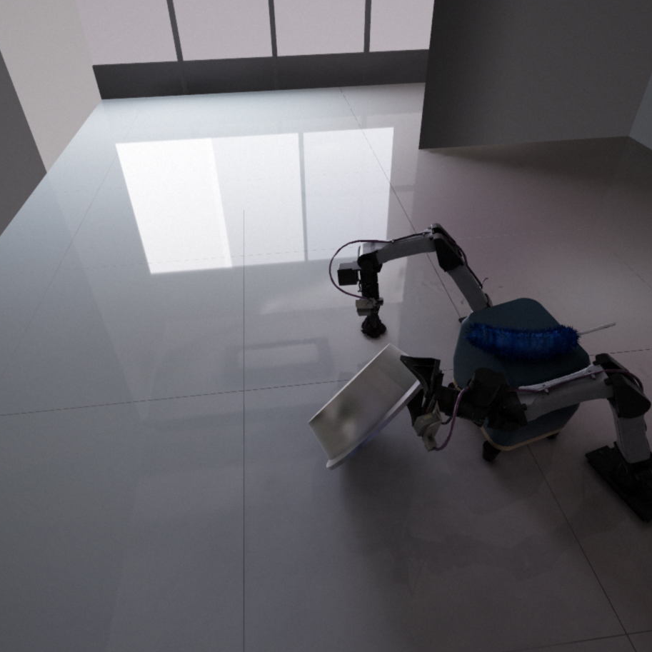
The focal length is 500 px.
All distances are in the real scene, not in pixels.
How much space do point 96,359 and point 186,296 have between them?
42.2 cm

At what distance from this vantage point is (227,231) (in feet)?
7.79

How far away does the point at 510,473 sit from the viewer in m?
1.37

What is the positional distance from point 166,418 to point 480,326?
3.122 ft

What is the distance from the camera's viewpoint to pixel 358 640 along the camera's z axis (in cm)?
106.9

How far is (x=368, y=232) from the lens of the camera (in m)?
2.35

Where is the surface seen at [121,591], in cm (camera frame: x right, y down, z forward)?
(-46.3, 60.1, 114.6)

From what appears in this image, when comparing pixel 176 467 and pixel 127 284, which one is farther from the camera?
pixel 127 284

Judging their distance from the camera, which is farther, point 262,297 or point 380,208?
point 380,208

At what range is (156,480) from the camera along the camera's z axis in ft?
4.47

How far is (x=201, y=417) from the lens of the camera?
1525 millimetres

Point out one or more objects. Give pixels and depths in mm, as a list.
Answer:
- blue feather duster (567, 339): 1249 mm
- basin (357, 404): 1158 mm

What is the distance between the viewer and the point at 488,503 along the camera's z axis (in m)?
1.30

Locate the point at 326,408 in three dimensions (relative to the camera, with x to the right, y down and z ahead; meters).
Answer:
(0.001, 0.193, 1.190)

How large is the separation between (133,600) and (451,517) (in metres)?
0.77

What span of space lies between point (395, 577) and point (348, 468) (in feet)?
0.99

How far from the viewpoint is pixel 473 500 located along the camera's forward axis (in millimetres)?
1309

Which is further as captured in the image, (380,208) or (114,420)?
(380,208)
